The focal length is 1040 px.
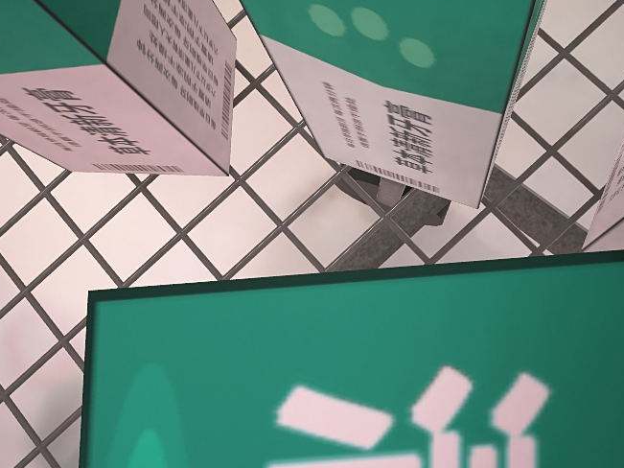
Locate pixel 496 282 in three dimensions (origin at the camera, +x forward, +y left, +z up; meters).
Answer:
(0.075, -0.013, -0.004)

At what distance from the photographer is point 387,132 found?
264mm

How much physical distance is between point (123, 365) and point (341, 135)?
0.219 meters

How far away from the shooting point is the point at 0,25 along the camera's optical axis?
0.194 meters

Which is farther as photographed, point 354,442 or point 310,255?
point 310,255

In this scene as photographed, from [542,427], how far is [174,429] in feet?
0.086

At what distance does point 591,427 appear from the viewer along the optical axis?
73 millimetres

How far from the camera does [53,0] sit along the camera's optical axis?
18.7 centimetres

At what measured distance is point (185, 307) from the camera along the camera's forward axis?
0.250 feet

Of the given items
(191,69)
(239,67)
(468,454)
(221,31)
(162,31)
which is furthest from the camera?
(239,67)

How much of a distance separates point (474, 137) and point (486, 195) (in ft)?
1.427

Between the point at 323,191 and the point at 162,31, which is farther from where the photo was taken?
the point at 323,191

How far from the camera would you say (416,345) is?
7.4 cm

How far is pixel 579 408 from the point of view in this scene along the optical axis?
7.3 cm

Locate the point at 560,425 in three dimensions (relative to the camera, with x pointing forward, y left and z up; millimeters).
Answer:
(73, -18, -14)

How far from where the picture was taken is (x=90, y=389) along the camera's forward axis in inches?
2.98

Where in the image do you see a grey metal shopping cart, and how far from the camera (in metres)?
(408, 211), 0.668 metres
